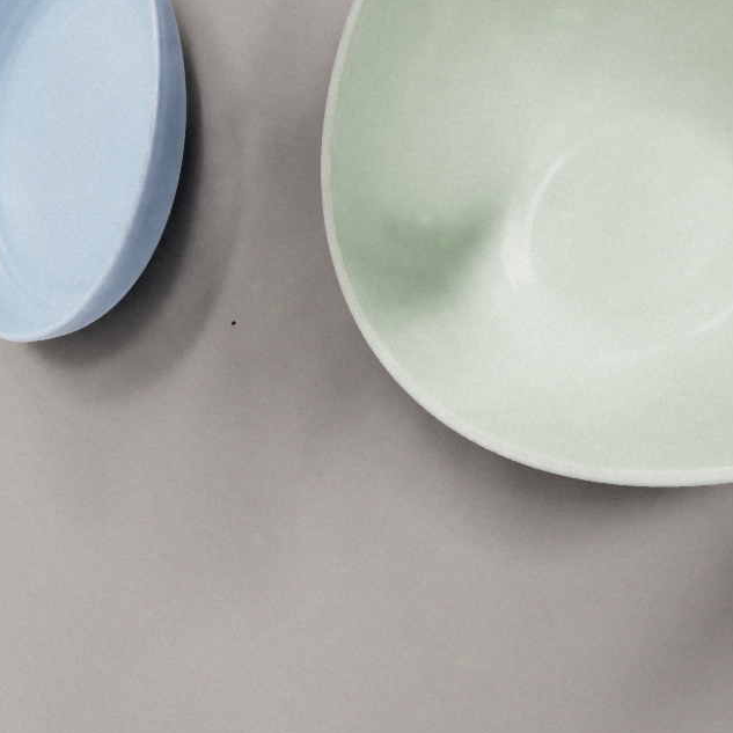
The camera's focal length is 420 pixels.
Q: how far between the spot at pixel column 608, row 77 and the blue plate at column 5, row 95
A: approximately 0.318 m
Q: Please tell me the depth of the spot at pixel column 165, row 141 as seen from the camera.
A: approximately 0.196 m
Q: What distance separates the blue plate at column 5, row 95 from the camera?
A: approximately 0.297 m
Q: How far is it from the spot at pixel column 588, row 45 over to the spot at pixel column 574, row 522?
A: approximately 0.132 m
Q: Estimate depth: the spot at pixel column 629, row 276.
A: approximately 0.118 m
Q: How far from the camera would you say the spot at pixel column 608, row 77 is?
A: approximately 0.126 m
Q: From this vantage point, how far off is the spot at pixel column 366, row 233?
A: approximately 0.117 m
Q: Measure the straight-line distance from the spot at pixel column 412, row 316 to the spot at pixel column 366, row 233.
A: approximately 0.023 m
